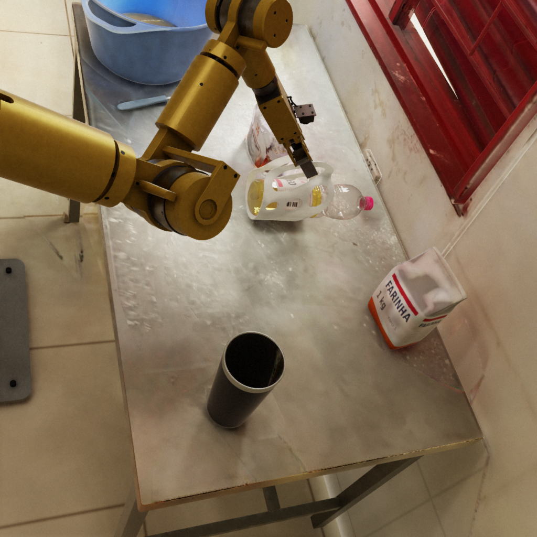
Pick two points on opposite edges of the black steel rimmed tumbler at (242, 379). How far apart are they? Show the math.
Actual size ≈ 8.4 cm
Edges: (217, 371), (272, 390)
Size in pixels = √((272 − 217)² + (390 − 371)²) = 58 px
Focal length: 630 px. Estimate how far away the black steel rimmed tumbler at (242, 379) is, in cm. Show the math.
Distance = focal length × actual size / size in pixels = 630 × 8.4 / 58 = 91.2 cm
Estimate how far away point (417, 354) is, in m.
1.161
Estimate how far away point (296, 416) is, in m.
1.025
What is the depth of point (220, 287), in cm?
112.7
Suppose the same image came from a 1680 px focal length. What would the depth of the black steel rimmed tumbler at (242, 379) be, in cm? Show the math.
Distance = focal length × actual size / size in pixels = 1680 × 8.4 / 58 = 243.3 cm
